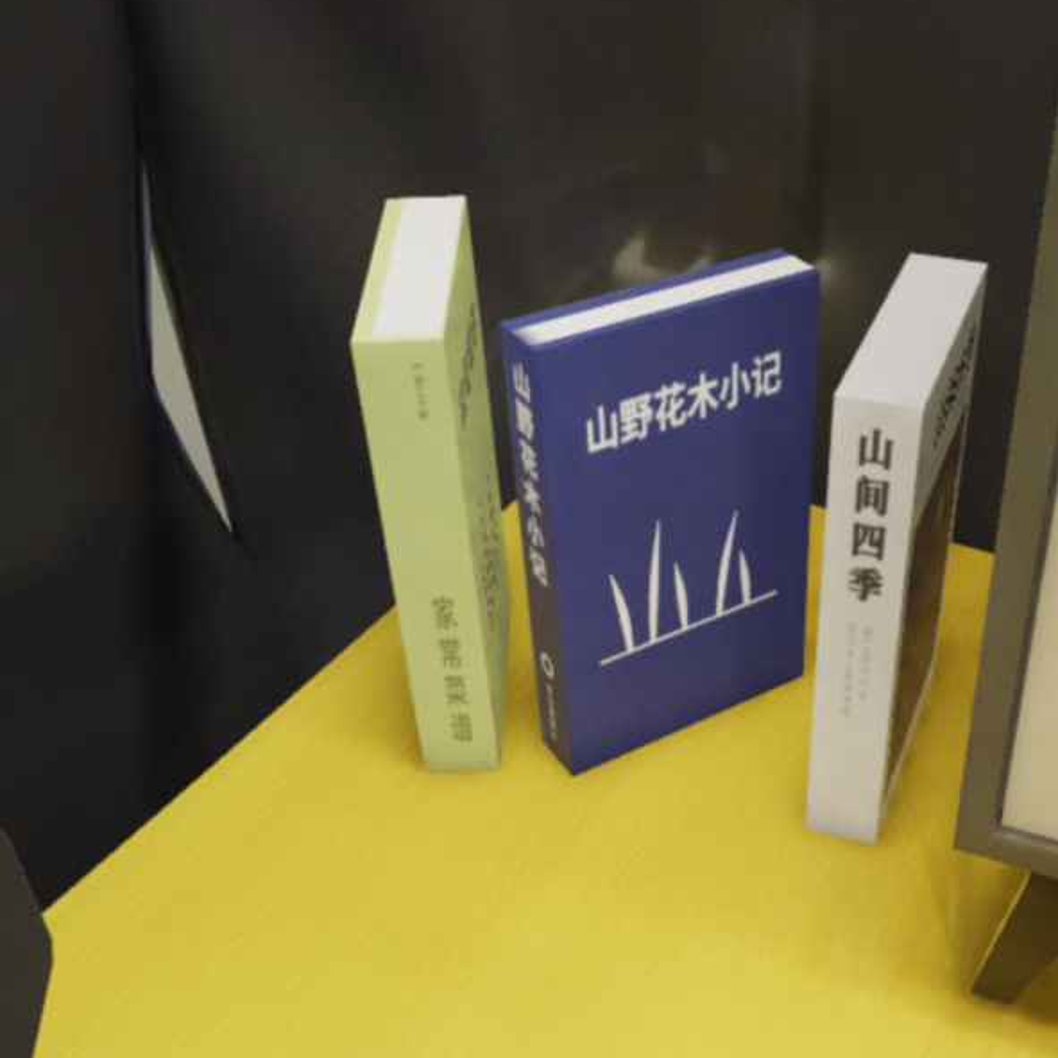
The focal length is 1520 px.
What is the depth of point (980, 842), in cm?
62.4
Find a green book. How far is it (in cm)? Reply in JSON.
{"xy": [446, 443], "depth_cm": 69.8}
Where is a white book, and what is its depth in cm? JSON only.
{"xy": [908, 555], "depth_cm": 67.4}
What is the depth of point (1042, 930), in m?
0.668
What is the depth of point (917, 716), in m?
0.859
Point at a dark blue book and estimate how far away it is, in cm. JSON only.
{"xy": [632, 502], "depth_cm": 74.6}
